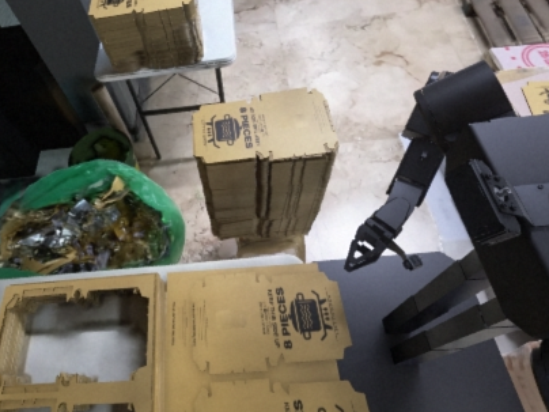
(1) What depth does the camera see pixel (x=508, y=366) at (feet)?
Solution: Roughly 5.4 ft.
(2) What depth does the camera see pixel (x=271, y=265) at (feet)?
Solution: Roughly 3.5 ft.
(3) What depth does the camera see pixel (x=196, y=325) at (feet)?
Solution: Roughly 3.2 ft.
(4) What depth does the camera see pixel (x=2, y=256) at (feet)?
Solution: Roughly 4.6 ft.
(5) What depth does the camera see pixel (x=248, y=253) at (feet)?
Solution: Roughly 4.9 ft.
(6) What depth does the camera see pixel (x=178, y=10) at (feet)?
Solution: Roughly 3.9 ft.
